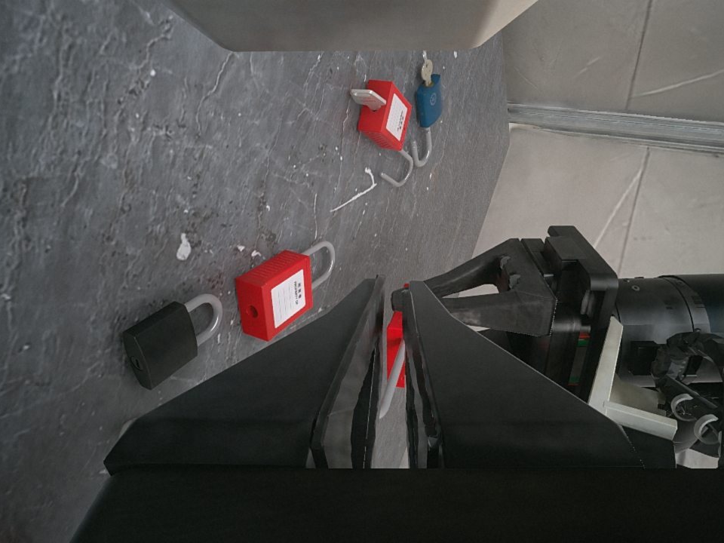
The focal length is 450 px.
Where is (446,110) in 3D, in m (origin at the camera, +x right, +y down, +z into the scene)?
(0.095, -0.178, 0.495)

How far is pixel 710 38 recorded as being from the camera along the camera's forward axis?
57.2cm

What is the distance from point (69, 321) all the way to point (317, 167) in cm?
17.3

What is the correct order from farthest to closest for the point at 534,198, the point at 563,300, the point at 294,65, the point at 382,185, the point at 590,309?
the point at 534,198 > the point at 382,185 > the point at 294,65 > the point at 563,300 > the point at 590,309

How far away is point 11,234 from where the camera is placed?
0.169 metres

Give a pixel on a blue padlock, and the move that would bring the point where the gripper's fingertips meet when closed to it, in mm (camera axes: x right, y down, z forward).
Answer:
[430, 100], offset (55, -165, 293)

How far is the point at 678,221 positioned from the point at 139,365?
763 millimetres

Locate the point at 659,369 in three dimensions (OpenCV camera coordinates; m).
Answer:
(0.136, 0.045, 0.195)

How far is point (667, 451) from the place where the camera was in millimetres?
153

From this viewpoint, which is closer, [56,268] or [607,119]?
[56,268]

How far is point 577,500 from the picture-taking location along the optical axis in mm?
39

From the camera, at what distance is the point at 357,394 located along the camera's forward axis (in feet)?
0.237

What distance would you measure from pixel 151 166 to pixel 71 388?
0.324 ft

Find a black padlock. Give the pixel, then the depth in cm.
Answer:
(171, 331), 22.1 cm

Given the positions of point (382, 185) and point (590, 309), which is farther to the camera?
point (382, 185)

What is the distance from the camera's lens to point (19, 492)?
0.192 meters

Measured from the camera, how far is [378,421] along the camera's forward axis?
108mm

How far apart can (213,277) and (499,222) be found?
60.4cm

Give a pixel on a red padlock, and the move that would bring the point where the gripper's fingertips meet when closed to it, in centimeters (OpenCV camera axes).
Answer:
(383, 124), offset (0.8, -11.5, 20.9)

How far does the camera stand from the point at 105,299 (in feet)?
0.670
